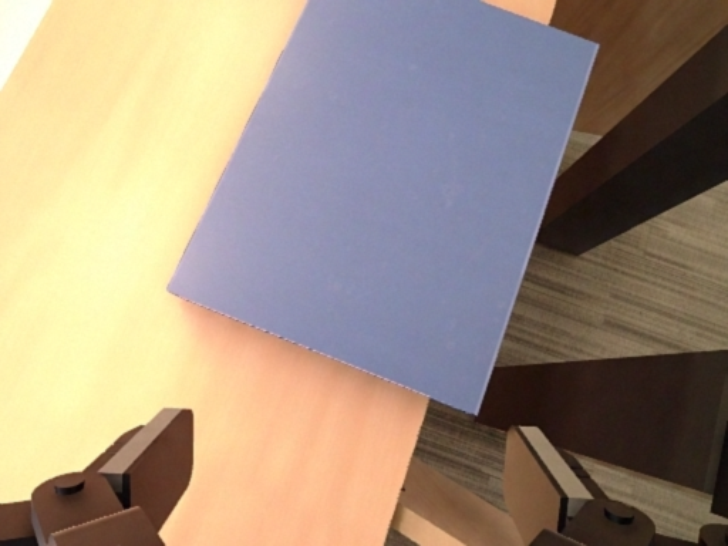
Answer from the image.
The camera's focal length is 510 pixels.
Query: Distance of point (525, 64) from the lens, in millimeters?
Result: 410
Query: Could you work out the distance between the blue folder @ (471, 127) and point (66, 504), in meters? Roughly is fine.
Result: 0.37
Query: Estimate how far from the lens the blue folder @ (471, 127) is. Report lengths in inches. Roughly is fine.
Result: 16
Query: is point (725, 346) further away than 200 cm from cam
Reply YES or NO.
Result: NO.
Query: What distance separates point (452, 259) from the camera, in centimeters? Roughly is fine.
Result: 37
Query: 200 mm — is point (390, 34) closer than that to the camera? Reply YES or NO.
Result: NO.
